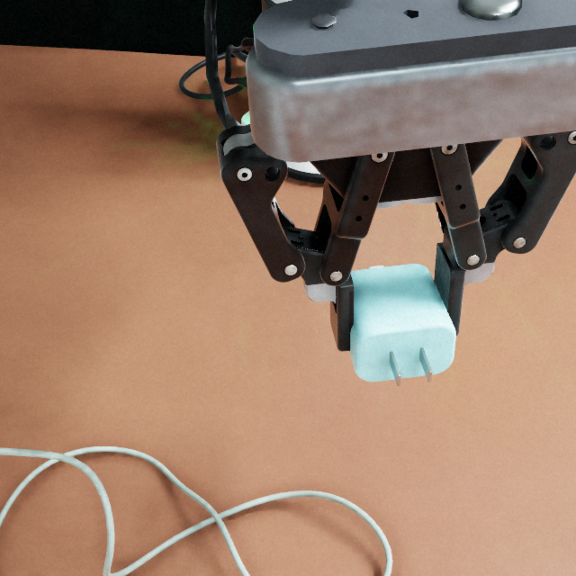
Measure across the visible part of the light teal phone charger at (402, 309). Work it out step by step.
Physical span ≈ 5.1 cm
Endpoints: (402, 264), (402, 377)
Apparent span = 377 − 264 = 113 px
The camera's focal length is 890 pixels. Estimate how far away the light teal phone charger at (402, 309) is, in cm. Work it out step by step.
Distance from the camera = focal length × physical span / apparent span = 890 × 5.1 / 113 = 40.2 cm
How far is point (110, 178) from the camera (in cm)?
82.5
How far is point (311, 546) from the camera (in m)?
0.49
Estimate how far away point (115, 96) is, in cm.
96.0
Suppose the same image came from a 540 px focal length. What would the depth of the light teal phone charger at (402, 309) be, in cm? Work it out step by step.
Distance from the camera = focal length × physical span / apparent span = 540 × 5.1 / 113 = 24.4 cm
